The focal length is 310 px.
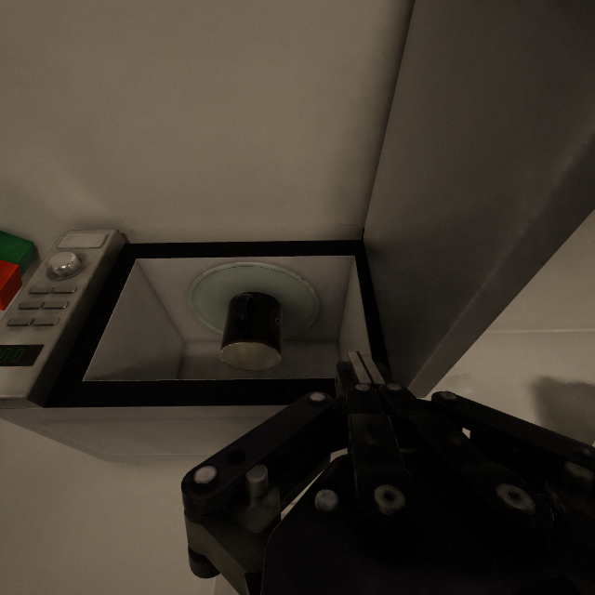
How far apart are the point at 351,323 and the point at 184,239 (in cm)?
27.8

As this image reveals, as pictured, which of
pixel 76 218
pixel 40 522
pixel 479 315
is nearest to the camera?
pixel 479 315

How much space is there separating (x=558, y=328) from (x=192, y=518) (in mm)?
847

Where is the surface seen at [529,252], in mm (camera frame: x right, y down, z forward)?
(107, -21, 143)

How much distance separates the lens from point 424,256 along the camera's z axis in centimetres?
23.2

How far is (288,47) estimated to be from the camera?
0.29 m

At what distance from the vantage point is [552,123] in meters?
0.12

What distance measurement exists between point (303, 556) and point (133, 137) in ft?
1.35

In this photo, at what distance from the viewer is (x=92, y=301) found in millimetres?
374

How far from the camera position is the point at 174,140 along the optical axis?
351 millimetres

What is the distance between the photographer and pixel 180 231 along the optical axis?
45.3cm

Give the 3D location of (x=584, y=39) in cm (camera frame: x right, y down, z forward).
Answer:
(9.6, -8.7, 10.4)

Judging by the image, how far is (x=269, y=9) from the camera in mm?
265

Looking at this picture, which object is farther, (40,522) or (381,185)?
(40,522)

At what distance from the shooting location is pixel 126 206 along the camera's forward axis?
42.0 centimetres

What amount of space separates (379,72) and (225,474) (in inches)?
14.14

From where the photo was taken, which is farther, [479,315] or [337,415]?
[479,315]

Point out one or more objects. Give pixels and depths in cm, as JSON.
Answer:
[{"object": "microwave glass plate", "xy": [211, 309], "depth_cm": 51.2}, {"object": "cup", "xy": [256, 352], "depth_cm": 50.2}]
